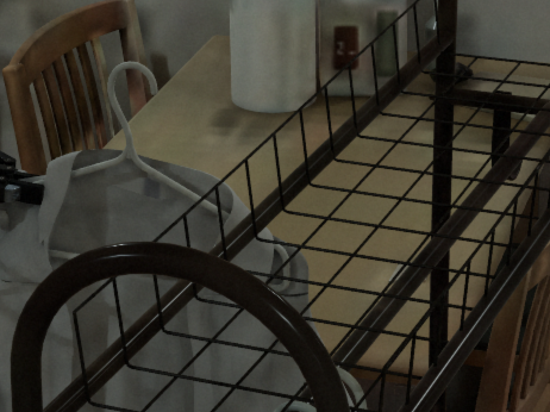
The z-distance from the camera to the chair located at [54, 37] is 3.99 metres.
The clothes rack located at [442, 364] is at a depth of 1.36 metres.
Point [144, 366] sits 2.26 metres from the camera.
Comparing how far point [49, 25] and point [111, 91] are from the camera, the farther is point [49, 25].
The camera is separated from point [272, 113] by 3.83 metres.
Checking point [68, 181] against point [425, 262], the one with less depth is point [425, 262].
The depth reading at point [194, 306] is 2.17 metres.
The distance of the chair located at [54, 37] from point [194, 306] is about 1.90 metres.
